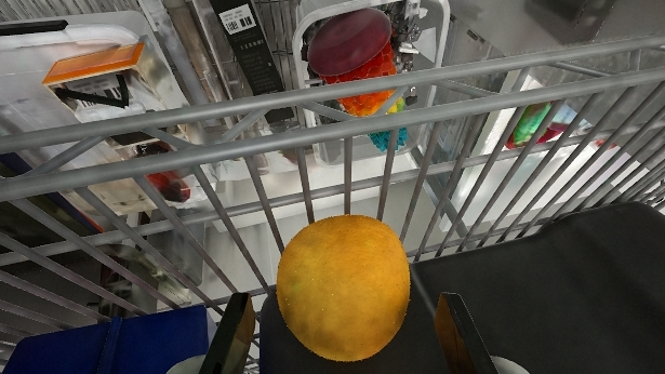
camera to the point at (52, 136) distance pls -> The point at (52, 136) is at a depth of 106 mm.
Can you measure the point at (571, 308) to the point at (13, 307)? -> The real-world distance between the point at (571, 308) and the point at (13, 307) is approximately 334 mm.
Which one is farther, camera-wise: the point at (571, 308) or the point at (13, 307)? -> Ranking the point at (571, 308) and the point at (13, 307) by depth, the farther comes out as the point at (571, 308).
